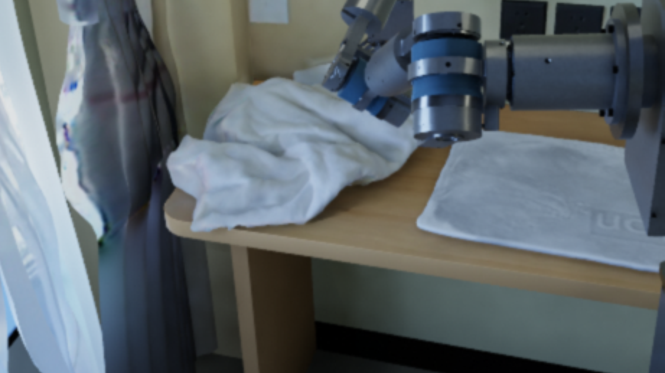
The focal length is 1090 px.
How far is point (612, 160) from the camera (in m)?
2.014
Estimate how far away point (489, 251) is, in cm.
184.0
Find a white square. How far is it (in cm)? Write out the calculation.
Pixel: (258, 3)
Endpoints: (248, 4), (286, 4)
Apparent span = 286 - 248 = 38 px
Real span ~ 8.5 cm
Depth = focal length * real span / apparent span = 1090 * 8.5 / 38 = 243.8 cm
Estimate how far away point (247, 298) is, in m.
2.268
